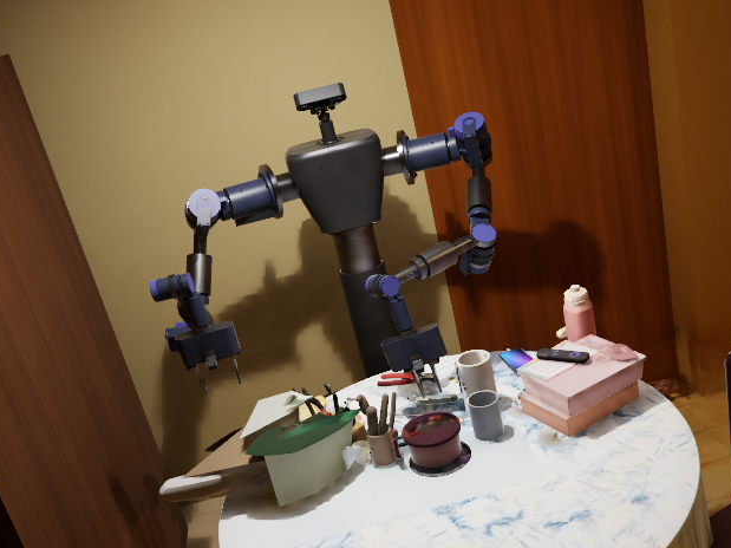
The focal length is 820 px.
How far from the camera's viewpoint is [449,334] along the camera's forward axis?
331.3 cm

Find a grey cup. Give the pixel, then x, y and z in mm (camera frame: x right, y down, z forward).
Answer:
(480, 402), at (296, 331, 2108)

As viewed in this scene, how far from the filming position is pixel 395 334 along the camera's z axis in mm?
2765

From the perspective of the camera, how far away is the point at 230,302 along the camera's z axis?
10.418 feet

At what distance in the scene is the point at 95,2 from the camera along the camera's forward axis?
2.785 m

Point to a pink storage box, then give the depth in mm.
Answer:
(585, 387), 1965 mm

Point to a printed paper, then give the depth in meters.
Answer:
(540, 371), 2.085 meters

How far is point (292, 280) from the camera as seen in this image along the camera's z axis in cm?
317.1

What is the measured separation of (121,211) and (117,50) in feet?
1.863

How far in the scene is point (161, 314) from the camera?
3163 mm

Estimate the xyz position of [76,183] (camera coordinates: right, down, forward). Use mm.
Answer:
(-1033, -322, 2971)

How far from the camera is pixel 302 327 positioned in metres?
3.239

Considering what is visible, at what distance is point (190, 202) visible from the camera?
244.3 cm

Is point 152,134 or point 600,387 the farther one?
point 152,134

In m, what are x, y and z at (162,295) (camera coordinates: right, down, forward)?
(-0.534, 0.058, 2.175)

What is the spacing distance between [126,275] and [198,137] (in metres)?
0.593

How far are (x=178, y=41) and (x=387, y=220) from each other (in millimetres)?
975

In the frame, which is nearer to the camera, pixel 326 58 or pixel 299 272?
pixel 326 58

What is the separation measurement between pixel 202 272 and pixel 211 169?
0.616 m

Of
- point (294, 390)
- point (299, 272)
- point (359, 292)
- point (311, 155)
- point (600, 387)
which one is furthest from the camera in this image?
point (299, 272)
